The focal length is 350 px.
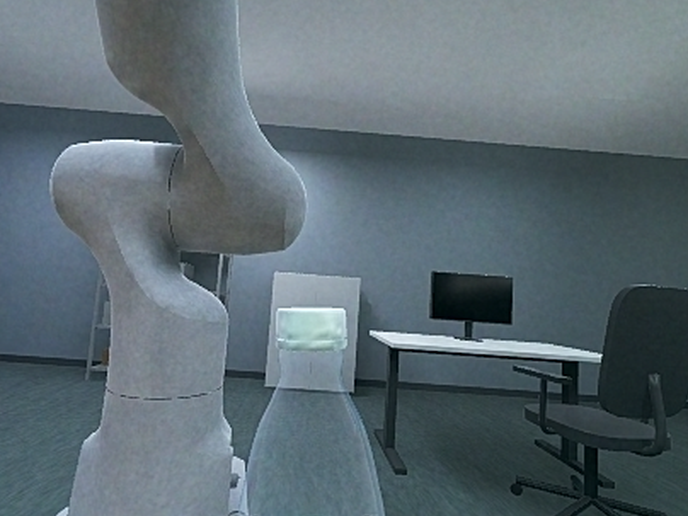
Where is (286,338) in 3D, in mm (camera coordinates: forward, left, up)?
(140, 26, -33)

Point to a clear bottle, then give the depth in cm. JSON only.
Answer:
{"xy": [314, 452], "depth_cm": 12.6}

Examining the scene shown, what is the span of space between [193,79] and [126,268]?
6.67 inches

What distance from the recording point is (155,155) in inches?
12.27

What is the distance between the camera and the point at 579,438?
1584 millimetres

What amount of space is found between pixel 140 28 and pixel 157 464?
345mm

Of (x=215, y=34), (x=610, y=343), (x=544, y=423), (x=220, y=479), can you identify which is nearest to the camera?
(x=215, y=34)

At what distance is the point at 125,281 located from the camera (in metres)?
0.291

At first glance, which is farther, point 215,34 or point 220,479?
point 220,479

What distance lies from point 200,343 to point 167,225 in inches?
4.52

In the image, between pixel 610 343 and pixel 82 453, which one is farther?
pixel 610 343

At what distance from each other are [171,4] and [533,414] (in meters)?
2.103

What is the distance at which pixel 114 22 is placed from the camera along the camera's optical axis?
0.792 ft

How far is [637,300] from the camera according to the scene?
60.31 inches

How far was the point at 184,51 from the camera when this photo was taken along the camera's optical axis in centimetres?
25.5

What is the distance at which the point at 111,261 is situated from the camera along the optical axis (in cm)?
29.4

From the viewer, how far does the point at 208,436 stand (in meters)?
0.312

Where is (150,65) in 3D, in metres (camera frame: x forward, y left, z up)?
(0.252, 0.150, 0.145)
